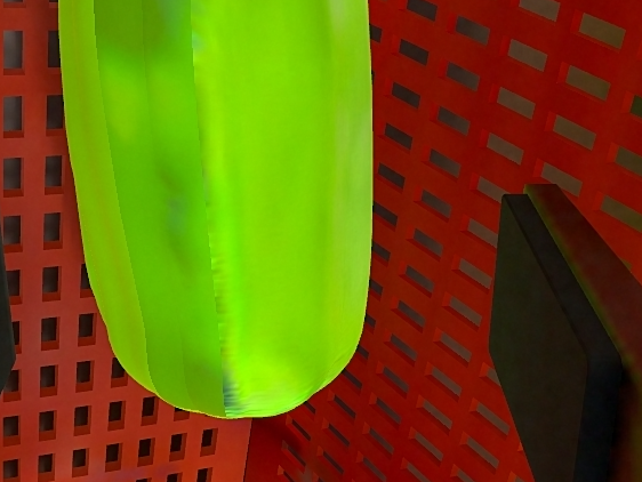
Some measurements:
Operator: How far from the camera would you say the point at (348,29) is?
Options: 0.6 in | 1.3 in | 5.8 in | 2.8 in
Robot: 5.8 in
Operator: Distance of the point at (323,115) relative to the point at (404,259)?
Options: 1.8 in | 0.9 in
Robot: 1.8 in
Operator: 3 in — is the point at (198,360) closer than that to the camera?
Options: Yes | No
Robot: No
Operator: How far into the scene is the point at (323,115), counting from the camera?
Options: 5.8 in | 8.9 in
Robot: 5.8 in
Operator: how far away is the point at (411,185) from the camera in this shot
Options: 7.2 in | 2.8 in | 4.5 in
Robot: 7.2 in
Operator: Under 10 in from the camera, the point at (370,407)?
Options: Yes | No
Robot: Yes
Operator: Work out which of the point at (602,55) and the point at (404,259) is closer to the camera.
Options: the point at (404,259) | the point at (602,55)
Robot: the point at (602,55)
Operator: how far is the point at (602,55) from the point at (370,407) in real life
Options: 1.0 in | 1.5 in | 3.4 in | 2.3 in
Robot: 3.4 in
